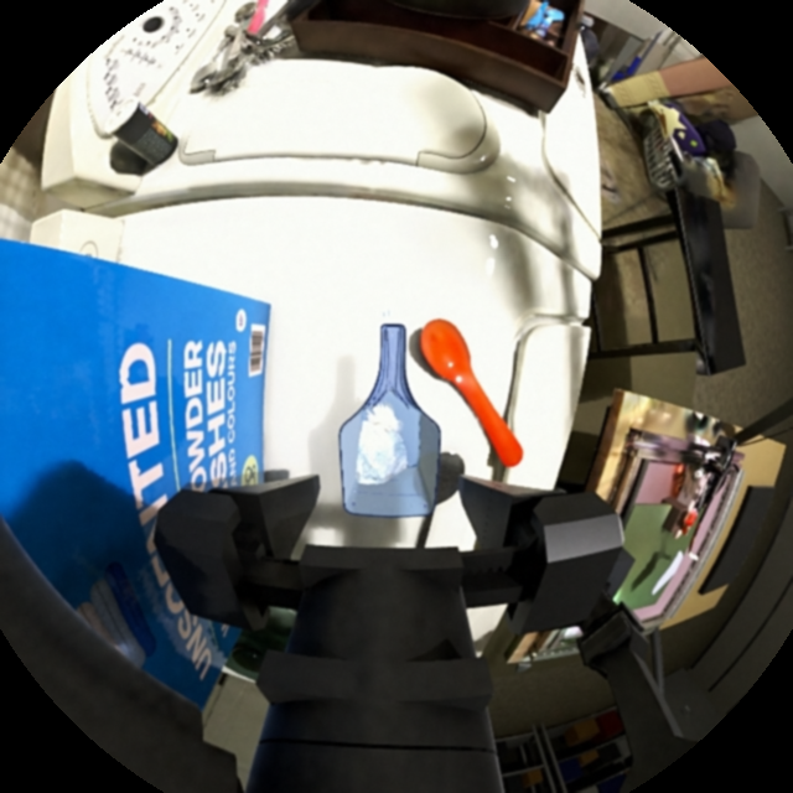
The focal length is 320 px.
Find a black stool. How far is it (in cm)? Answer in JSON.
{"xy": [696, 233], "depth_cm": 44.0}
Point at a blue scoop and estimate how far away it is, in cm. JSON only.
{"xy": [387, 480], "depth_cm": 24.9}
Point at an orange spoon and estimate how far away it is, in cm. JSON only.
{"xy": [440, 347], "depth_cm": 25.3}
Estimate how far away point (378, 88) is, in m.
0.20
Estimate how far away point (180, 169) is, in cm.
22.0
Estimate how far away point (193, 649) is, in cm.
12.3
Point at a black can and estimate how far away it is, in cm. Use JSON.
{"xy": [154, 149], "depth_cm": 18.7}
